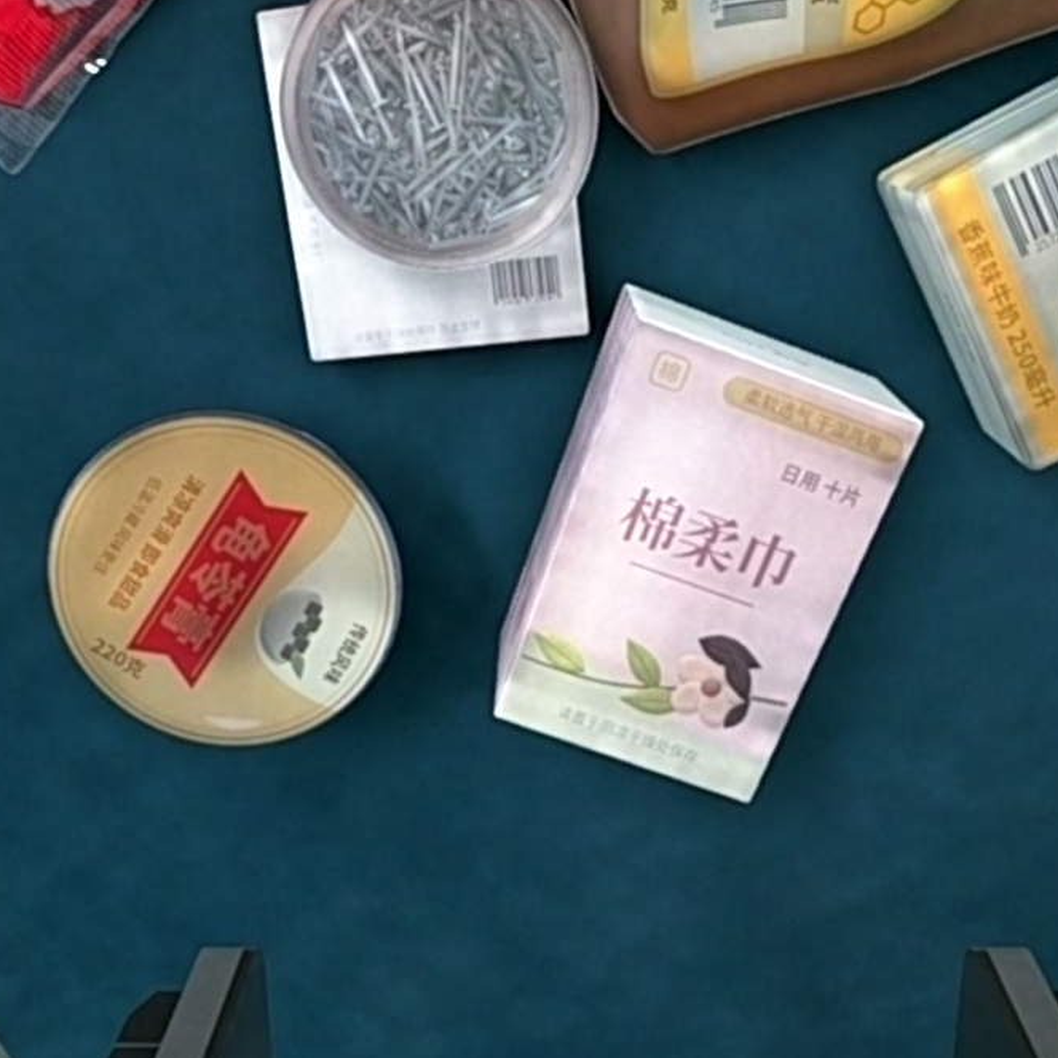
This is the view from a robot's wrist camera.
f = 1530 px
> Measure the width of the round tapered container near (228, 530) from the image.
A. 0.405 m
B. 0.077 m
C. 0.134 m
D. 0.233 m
B
